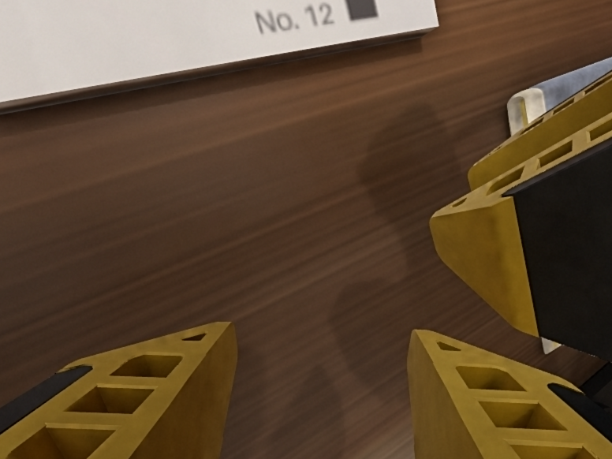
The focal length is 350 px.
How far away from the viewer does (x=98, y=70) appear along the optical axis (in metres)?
0.12

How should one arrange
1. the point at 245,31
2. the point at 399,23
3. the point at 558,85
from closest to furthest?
the point at 245,31 → the point at 399,23 → the point at 558,85

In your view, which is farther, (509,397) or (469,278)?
(469,278)

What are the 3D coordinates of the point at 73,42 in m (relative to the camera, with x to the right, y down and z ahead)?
(-0.073, -0.059, 0.117)

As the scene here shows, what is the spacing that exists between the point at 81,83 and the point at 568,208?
14.1 centimetres

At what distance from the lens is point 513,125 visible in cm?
20.0

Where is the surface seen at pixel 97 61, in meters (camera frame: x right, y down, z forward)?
(-0.068, -0.055, 0.120)

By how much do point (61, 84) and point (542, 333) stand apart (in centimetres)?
15.5

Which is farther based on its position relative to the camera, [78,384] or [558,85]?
[558,85]

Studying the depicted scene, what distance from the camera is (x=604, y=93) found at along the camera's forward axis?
0.353ft

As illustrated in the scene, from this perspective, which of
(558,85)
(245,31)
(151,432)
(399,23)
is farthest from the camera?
(558,85)

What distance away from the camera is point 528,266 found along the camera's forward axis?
73mm

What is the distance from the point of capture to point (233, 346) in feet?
0.32

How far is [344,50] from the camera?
0.16 meters

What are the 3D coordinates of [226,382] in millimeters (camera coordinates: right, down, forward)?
(-20, 40, 90)

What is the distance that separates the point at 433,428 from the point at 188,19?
146 millimetres

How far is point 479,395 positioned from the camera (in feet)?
0.19

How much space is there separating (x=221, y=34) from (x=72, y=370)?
119 millimetres

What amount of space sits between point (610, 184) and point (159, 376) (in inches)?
3.83

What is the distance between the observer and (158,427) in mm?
53

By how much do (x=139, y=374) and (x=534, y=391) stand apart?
7.9 cm

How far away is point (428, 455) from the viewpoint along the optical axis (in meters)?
0.07

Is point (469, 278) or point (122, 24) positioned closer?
point (469, 278)
